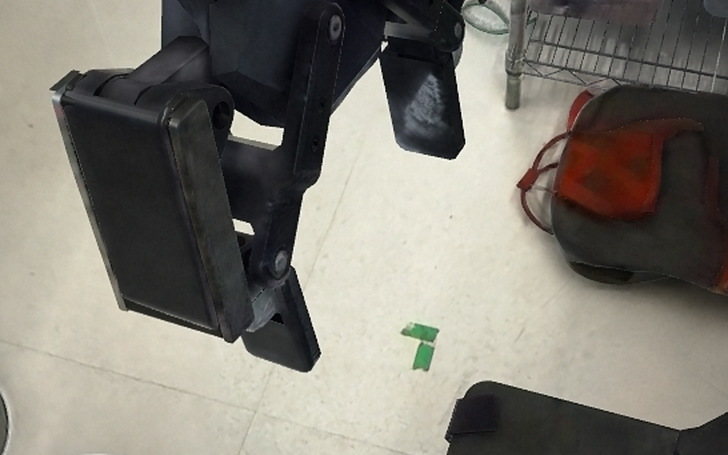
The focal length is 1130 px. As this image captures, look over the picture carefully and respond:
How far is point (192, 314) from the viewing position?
9.83 inches

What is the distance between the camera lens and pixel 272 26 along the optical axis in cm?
25.0

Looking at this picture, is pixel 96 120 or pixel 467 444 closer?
pixel 96 120

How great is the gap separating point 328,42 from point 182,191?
0.055m

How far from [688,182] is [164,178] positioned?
1476 millimetres

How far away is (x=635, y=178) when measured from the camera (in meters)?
1.599

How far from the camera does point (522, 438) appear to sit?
2.485ft

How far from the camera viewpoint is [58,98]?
23.2 centimetres

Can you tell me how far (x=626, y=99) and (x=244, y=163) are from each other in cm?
146.0

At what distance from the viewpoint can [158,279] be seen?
0.249 m

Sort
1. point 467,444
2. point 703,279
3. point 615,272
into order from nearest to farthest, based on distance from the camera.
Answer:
point 467,444 → point 703,279 → point 615,272

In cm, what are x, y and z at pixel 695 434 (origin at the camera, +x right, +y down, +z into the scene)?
(21.7, 13.5, 74.0)

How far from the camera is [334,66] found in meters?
0.264

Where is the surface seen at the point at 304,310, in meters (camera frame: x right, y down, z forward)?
(-0.015, 0.021, 0.290)

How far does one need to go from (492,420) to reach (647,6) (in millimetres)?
1079

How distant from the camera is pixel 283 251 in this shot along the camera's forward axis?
0.270 m

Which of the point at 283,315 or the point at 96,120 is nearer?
the point at 96,120

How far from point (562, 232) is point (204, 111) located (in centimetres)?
141.7

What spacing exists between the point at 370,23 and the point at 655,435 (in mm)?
537

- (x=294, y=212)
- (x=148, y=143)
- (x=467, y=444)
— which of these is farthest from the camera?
(x=467, y=444)

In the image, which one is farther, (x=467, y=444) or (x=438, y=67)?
(x=467, y=444)

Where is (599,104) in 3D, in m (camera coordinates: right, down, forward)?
(0.348, -0.181, 1.672)

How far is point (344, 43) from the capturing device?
27.9 centimetres
